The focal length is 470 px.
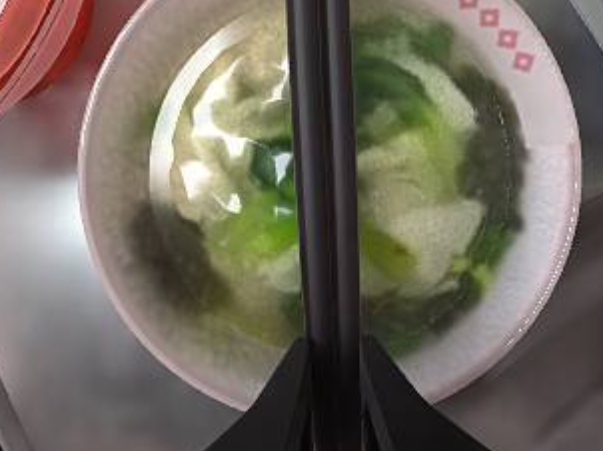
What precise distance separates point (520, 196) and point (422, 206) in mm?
42

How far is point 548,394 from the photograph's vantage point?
7.46 inches

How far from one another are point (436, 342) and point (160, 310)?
4.17 inches

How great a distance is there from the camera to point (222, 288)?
180 mm

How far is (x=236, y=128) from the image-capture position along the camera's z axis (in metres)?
0.169

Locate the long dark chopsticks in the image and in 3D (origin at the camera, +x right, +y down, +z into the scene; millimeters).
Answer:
(338, 116), at (8, -24, 99)

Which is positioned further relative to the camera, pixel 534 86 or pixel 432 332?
pixel 432 332

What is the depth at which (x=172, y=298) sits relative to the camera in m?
0.171

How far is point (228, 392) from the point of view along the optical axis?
6.25 inches

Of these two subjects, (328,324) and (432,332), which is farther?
(432,332)

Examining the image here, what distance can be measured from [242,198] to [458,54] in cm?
10.2

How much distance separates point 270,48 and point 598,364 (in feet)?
0.676

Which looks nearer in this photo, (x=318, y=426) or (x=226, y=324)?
(x=318, y=426)

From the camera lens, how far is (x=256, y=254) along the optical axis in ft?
0.571

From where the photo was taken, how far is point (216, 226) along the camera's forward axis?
17.6 centimetres

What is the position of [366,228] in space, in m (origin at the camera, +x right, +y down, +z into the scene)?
(0.024, 0.001, 0.174)

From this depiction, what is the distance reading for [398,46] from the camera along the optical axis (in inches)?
6.59

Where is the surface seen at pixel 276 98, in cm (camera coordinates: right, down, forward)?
(-0.9, -4.7, 16.9)
